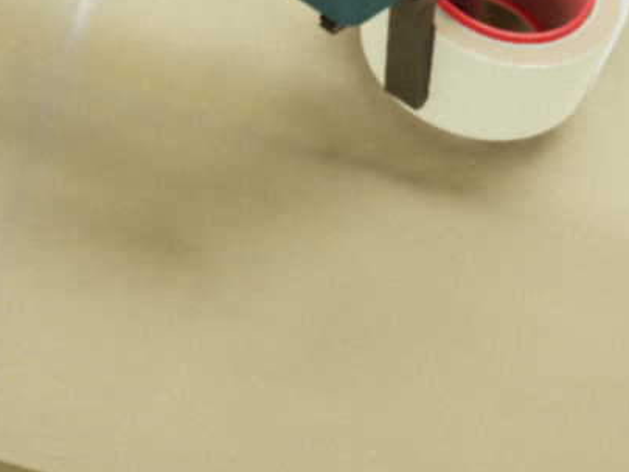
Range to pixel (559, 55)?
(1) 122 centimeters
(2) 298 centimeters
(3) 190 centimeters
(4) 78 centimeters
(4) 78 centimeters
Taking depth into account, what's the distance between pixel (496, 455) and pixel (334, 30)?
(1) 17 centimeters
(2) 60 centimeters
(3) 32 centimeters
(1) 17 centimeters
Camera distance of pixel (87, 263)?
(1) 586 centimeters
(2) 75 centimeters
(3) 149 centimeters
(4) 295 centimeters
(2) 75 centimeters
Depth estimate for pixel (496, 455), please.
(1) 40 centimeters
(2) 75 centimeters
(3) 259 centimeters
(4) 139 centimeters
(2) 75 centimeters
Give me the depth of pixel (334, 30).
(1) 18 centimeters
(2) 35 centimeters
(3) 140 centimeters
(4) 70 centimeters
(4) 70 centimeters
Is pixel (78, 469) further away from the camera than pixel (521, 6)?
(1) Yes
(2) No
(2) No
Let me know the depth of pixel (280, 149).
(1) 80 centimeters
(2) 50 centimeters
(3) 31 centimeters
(1) 80 centimeters
